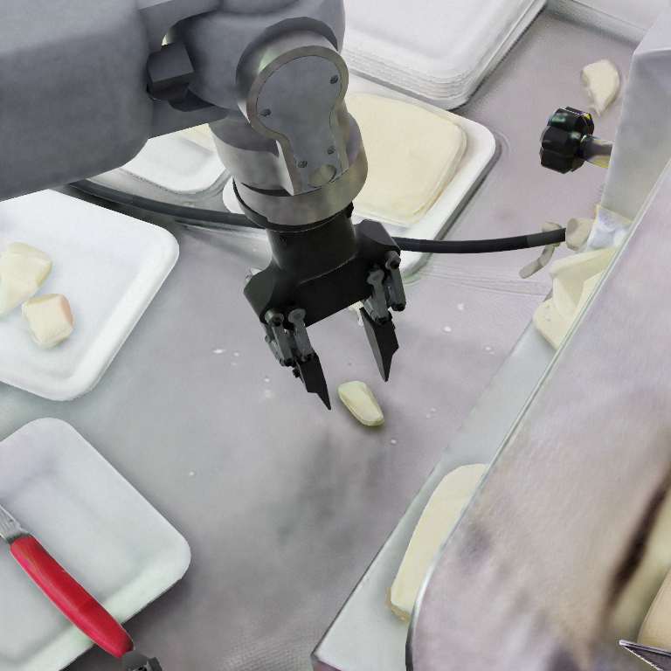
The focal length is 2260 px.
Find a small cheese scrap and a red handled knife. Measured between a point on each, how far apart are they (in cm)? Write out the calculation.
Small cheese scrap: at (357, 403), depth ≈ 141.5 cm
Red handled knife: at (91, 613), depth ≈ 130.2 cm
Offset across the image ≈ 19.4 cm
Depth offset = 141.5 - 130.2 = 11.3 cm
Distance = √(offset across the image² + depth offset²) = √(19.4² + 11.3²) = 22.5 cm
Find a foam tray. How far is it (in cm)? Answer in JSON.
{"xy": [415, 77], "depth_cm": 154.9}
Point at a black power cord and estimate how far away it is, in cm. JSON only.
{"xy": [440, 245], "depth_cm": 141.4}
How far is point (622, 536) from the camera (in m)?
0.96
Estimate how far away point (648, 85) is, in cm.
124.3
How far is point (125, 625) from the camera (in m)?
1.34
